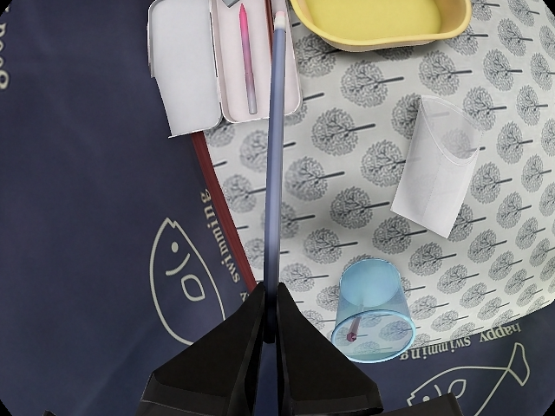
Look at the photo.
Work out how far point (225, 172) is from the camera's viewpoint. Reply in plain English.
That's 28.6 cm.
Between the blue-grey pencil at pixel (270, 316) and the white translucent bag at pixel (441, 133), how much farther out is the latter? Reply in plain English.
Estimated 9.7 cm.
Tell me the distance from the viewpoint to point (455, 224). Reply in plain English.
Point (455, 224) sits about 22.6 cm away.
